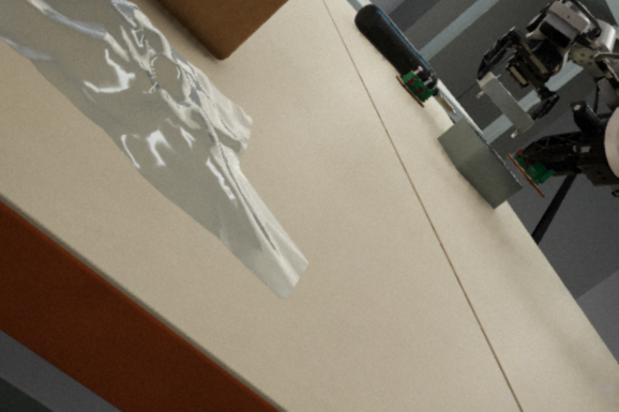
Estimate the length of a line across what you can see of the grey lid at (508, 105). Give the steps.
Physical size ≈ 8.1 cm
Edges: (484, 77), (528, 128)
Size in pixels = √((528 − 484)² + (128 − 77)²) = 67 px
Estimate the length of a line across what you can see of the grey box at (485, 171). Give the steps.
Physical size ≈ 10.2 cm
Edges: (448, 129), (509, 198)
Size in pixels = √((509 − 448)² + (198 − 129)²) = 92 px
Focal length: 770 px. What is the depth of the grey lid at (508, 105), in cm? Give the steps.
Distance = focal length × physical size / size in pixels = 770 × 8.1 / 67 = 93.1 cm
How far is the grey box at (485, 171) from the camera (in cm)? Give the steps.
Distance = focal length × physical size / size in pixels = 770 × 10.2 / 92 = 85.4 cm
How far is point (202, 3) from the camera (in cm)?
30.4
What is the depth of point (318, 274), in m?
0.240
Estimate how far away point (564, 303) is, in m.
0.776
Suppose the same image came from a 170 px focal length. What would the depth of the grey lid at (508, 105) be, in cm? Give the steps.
Distance = focal length × physical size / size in pixels = 170 × 8.1 / 67 = 20.6 cm
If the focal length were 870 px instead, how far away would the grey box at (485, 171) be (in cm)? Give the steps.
Distance = focal length × physical size / size in pixels = 870 × 10.2 / 92 = 96.5 cm
